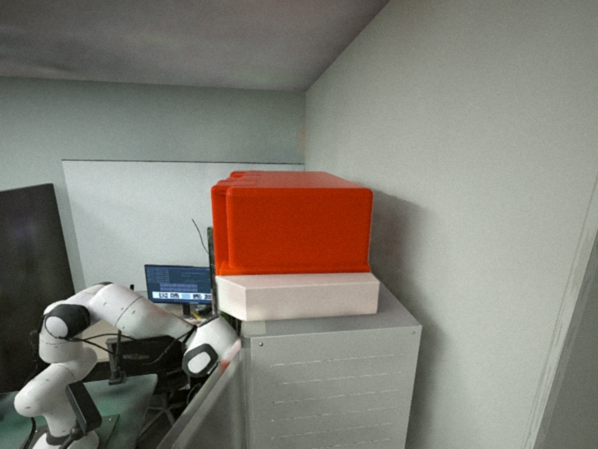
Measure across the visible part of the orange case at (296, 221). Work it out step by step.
Actual size ≈ 44.3 cm
Edge pixels: (212, 223), (371, 220)
Apparent size = sqrt((371 - 212)^2 + (223 - 220)^2) = 159 px
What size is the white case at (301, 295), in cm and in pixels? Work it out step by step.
Actual size ≈ 43.9 cm
Edge pixels: (216, 298), (378, 294)
Apparent size = sqrt((378 - 216)^2 + (298 - 294)^2) = 162 px
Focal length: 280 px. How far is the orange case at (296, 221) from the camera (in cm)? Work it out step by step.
Depth = focal length * actual size / apparent size = 280 * 44.3 / 159 = 78.0 cm
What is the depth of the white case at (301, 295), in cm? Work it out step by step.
Depth = focal length * actual size / apparent size = 280 * 43.9 / 162 = 75.9 cm
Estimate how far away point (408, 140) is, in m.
0.911
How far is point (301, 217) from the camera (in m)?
0.756
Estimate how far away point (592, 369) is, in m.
0.493
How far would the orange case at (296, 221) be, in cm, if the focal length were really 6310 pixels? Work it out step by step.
Depth = focal length * actual size / apparent size = 6310 * 44.3 / 159 = 1758.1 cm
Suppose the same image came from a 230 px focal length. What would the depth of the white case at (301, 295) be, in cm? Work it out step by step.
Depth = focal length * actual size / apparent size = 230 * 43.9 / 162 = 62.3 cm
